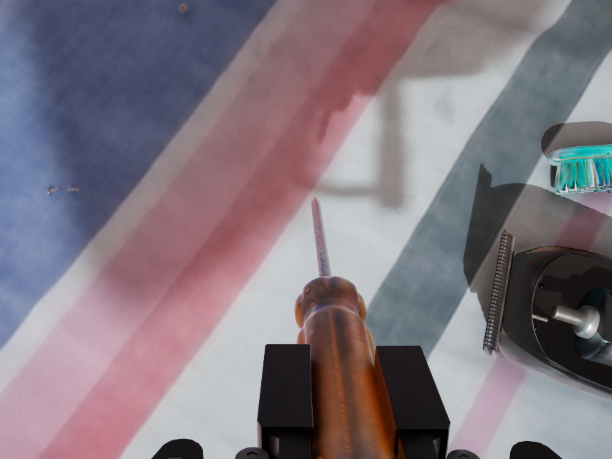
The depth of the black hair clipper seen at (592, 323) is 21.4 centimetres.
Taking depth into account, the black hair clipper seen at (592, 323) and pixel (161, 277) are 14.3 centimetres apart.
Relative to the camera, pixel (419, 180) sits at a depth of 25.4 centimetres.
Between pixel (524, 145) and pixel (117, 419), the more distant from the lens is pixel (524, 145).
In camera coordinates, pixel (544, 38) has a depth of 27.4 centimetres.
